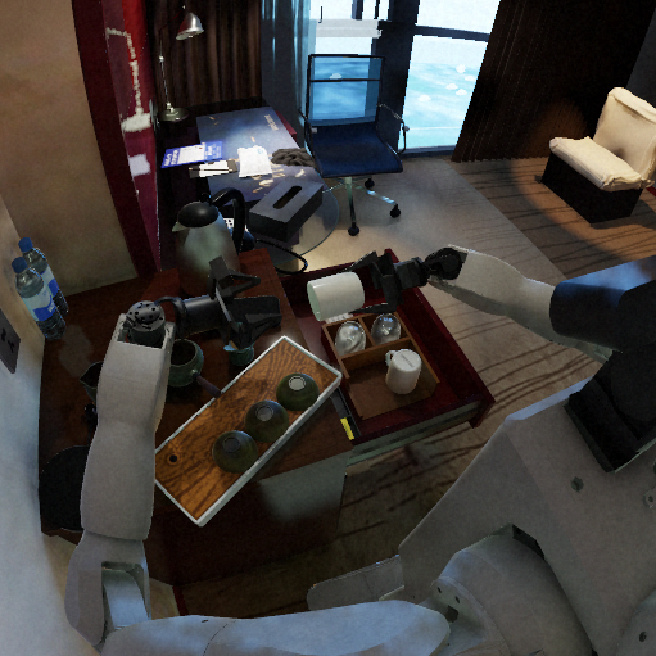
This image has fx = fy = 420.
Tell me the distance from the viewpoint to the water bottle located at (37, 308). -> 77.2 centimeters
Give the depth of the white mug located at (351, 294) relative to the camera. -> 76.1 centimeters
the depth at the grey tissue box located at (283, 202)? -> 135.8 centimeters
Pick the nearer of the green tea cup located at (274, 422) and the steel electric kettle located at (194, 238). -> The green tea cup
